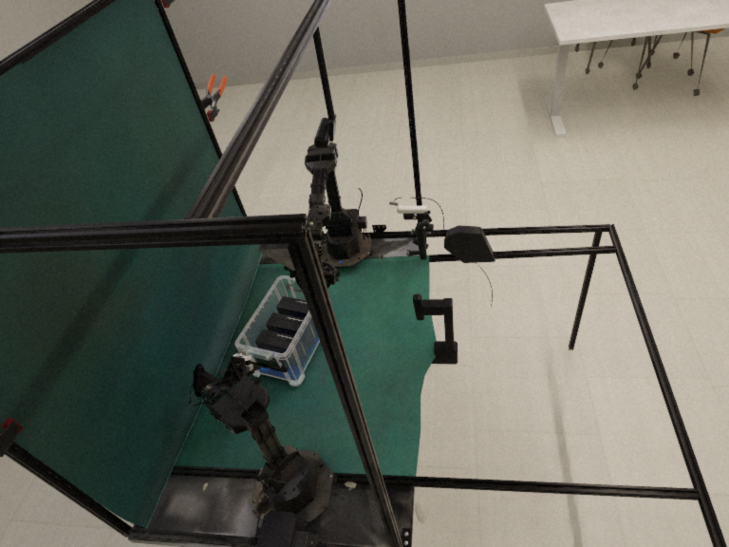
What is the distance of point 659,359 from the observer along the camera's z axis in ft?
4.604

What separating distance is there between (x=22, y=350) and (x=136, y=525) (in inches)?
23.71

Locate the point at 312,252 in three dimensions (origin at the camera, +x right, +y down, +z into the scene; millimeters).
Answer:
(-51, -21, 488)

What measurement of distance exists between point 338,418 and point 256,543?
15.15 inches

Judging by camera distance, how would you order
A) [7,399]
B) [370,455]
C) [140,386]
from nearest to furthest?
[370,455] < [7,399] < [140,386]

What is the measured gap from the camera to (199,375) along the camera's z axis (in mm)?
1346

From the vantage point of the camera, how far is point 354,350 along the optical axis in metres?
1.609

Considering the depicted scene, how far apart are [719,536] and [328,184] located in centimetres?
142.7

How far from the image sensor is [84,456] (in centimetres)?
112.4

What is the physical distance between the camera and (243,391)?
99.2 cm

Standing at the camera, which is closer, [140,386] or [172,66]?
[140,386]

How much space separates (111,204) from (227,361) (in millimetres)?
654

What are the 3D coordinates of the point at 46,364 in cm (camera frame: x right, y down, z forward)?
(-66.4, 19.0, 103.1)

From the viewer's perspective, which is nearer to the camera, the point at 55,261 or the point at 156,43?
the point at 55,261

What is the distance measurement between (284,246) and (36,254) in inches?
32.00

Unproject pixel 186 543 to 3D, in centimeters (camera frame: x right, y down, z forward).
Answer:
(-45.4, 68.9, 125.8)

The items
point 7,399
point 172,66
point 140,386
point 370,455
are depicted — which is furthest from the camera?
point 172,66

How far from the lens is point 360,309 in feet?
5.687

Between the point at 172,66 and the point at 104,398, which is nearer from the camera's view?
the point at 104,398

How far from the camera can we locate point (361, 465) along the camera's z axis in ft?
4.372

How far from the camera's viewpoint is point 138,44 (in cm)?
135.3

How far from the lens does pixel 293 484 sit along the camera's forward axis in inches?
47.74

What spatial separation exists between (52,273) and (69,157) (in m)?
0.266
